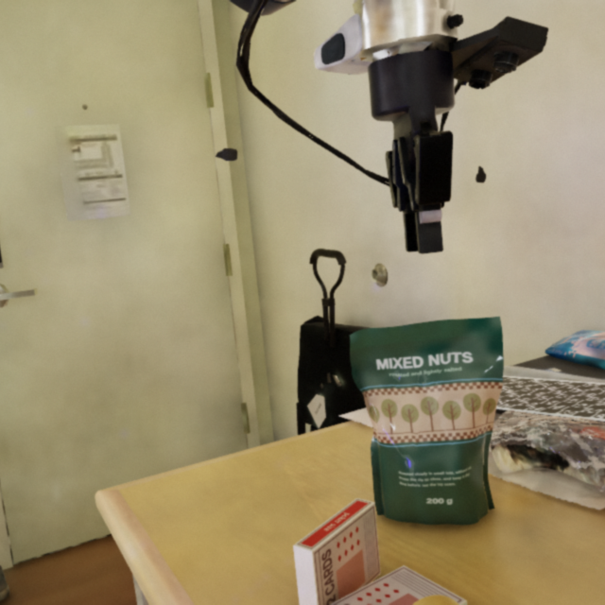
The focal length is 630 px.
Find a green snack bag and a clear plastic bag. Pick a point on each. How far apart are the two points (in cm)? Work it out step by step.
Green snack bag: at (418, 453), depth: about 60.5 cm
Clear plastic bag: at (601, 452), depth: about 65.2 cm
Offset in the image plane: about 20.0 cm
Depth offset = 65.2 - 60.5 = 4.7 cm
Total distance = sqrt(offset in the image plane^2 + depth offset^2) = sqrt(20.0^2 + 4.7^2) = 20.5 cm
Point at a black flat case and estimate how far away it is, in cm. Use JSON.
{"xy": [575, 368], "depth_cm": 102.0}
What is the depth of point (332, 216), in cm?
192.2
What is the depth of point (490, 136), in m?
1.320
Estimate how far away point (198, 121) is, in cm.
233.0
